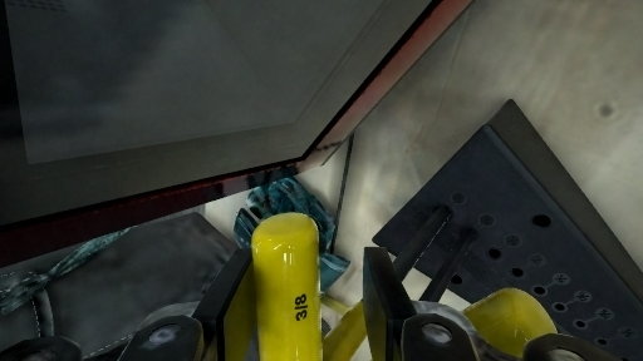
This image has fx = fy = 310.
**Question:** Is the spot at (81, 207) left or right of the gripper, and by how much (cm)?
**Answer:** Left 10.4cm

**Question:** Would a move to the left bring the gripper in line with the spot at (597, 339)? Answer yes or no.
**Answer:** No

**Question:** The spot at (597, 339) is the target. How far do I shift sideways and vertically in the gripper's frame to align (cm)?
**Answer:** Right 18.5cm, down 9.3cm

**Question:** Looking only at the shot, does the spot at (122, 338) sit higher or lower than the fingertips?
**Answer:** Lower

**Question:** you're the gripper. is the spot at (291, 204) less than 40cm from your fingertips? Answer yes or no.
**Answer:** Yes

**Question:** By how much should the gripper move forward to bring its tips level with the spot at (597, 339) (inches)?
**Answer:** 3.3in

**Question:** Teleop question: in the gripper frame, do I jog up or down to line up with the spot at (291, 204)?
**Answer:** Down

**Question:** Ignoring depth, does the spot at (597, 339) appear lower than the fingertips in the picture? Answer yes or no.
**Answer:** Yes

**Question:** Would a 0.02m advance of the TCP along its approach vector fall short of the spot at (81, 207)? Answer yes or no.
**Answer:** Yes

